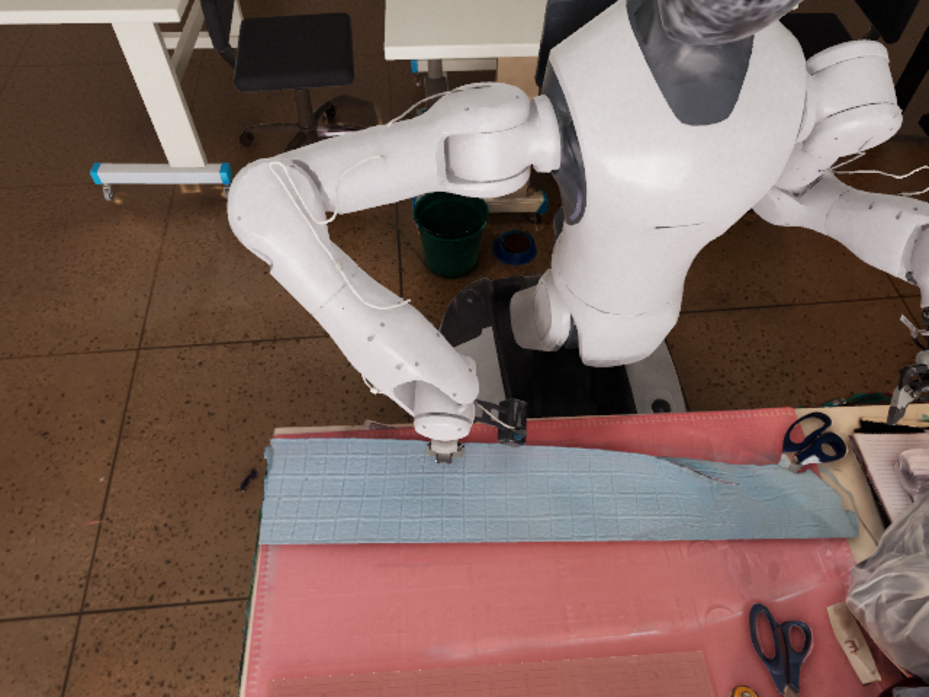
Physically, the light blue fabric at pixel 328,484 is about 0.899 m in length.
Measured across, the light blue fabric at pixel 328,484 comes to 0.155 m.
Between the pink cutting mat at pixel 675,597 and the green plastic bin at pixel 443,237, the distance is 1.468 m.
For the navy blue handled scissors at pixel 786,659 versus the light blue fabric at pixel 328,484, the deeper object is the light blue fabric.
